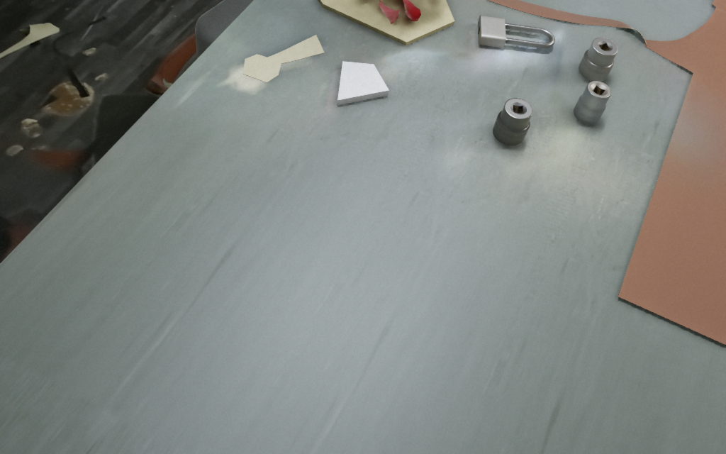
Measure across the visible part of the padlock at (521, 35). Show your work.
Real size: about 10.7 cm
Opposite edges: (477, 29), (555, 40)
Size in pixels = sqrt((555 - 477)^2 + (40 - 29)^2) = 79 px
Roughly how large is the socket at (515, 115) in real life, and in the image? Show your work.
Real size: about 5.7 cm
Opposite edges: (503, 143), (522, 99)
Size in pixels = sqrt((522 - 503)^2 + (143 - 99)^2) = 48 px
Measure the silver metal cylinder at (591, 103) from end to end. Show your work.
Real size: about 5.5 cm
Opposite edges: (582, 122), (602, 82)
Size in pixels = sqrt((602 - 582)^2 + (122 - 82)^2) = 45 px
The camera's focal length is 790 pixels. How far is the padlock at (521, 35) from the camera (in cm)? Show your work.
Distance from the camera = focal length * real size / size in pixels = 790 * 10.7 / 79 = 107.0 cm
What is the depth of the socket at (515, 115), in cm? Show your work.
Distance from the camera = focal length * real size / size in pixels = 790 * 5.7 / 48 = 93.8 cm
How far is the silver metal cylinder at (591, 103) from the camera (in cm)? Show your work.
Distance from the camera = focal length * real size / size in pixels = 790 * 5.5 / 45 = 96.6 cm
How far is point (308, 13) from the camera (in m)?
1.07
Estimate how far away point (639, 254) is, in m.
0.90
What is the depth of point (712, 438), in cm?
77.6
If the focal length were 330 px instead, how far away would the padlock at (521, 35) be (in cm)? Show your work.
Distance from the camera = focal length * real size / size in pixels = 330 * 10.7 / 79 = 44.7 cm
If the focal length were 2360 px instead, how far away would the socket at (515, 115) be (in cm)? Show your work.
Distance from the camera = focal length * real size / size in pixels = 2360 * 5.7 / 48 = 280.2 cm
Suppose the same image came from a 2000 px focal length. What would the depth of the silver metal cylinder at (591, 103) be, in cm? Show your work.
Distance from the camera = focal length * real size / size in pixels = 2000 * 5.5 / 45 = 244.4 cm
